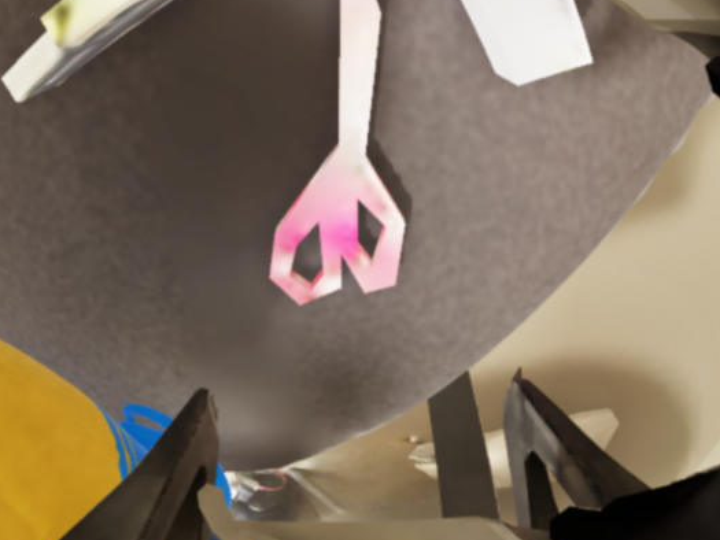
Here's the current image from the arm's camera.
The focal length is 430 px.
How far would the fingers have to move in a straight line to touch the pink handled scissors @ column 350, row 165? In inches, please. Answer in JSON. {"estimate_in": 3.4}
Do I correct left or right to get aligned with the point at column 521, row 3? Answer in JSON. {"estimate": "right"}
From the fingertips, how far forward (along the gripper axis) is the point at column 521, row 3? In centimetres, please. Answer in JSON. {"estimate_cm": 6.2}
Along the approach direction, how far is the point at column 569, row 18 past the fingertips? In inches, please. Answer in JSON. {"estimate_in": 2.4}
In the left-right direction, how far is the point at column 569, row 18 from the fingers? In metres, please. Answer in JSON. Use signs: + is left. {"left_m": -0.062}
